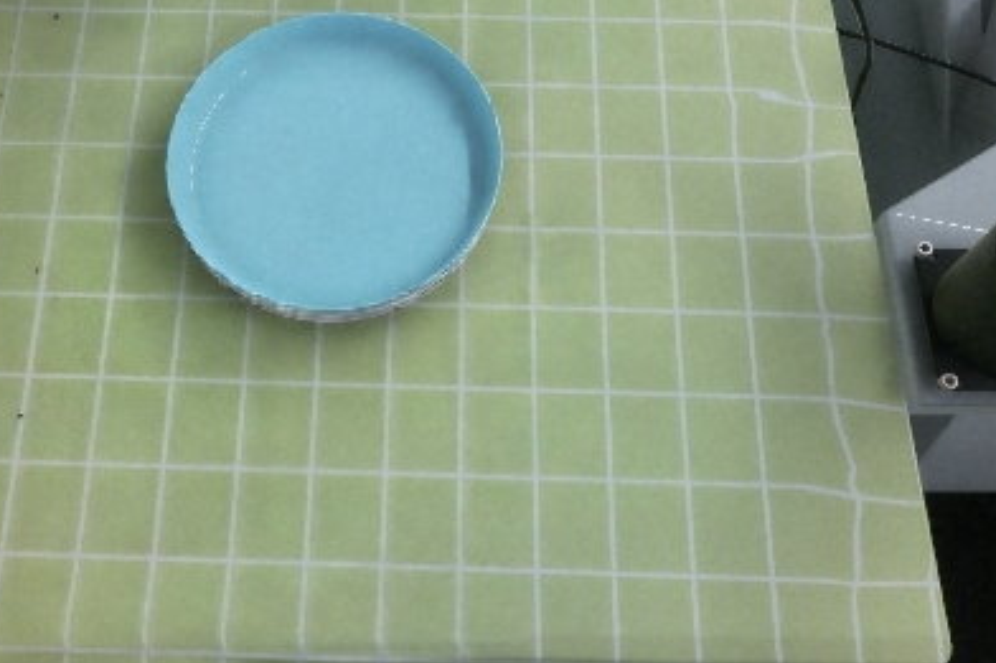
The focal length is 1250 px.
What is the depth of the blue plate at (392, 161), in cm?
69.5
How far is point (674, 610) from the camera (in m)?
0.627
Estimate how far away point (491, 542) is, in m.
0.643
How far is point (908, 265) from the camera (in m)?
0.689
